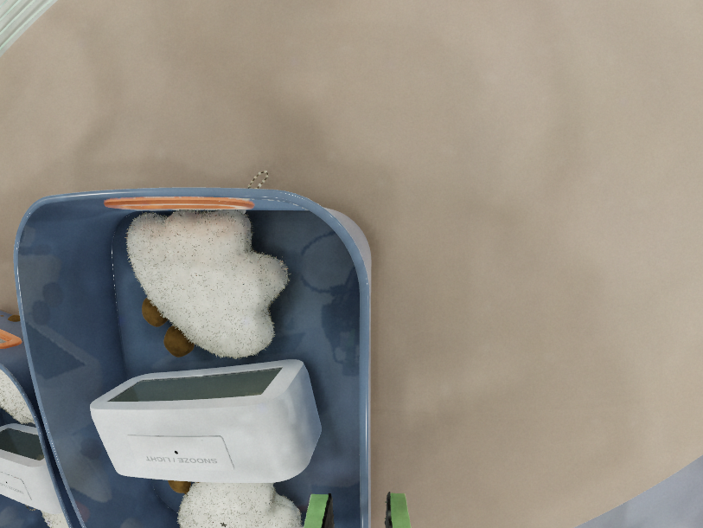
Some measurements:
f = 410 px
In the gripper frame, what's the up/down move from the current aim to the white digital clock at (259,400)?
Options: 44 millimeters up | 44 millimeters down
-> 44 millimeters up
Move the end effector until it points at the white plush at (210,284) — how far in each direction, sideways and vertical?
Options: 78 millimeters to the right, then 99 millimeters up | 78 millimeters to the left, then 99 millimeters up | 78 millimeters to the left, then 99 millimeters down | 78 millimeters to the right, then 99 millimeters down
-> 78 millimeters to the left, then 99 millimeters up
Please say whether the white digital clock at (259,400) lies to the right of the robot's hand.
Options: Yes | No
-> No
